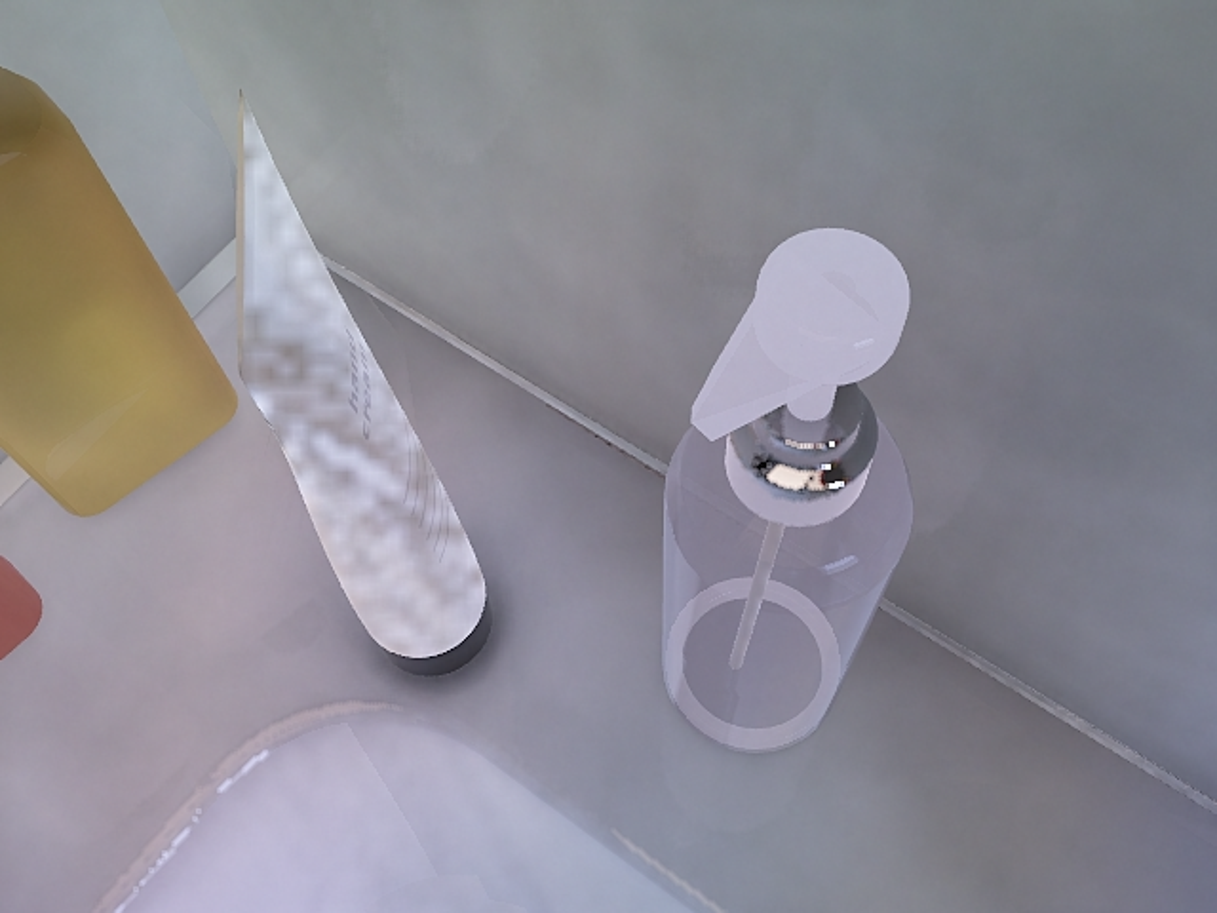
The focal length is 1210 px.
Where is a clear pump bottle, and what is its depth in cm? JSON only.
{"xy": [835, 531], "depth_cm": 25.1}
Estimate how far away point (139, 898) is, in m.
0.363
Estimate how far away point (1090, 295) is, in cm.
22.9
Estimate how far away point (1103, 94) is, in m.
0.193
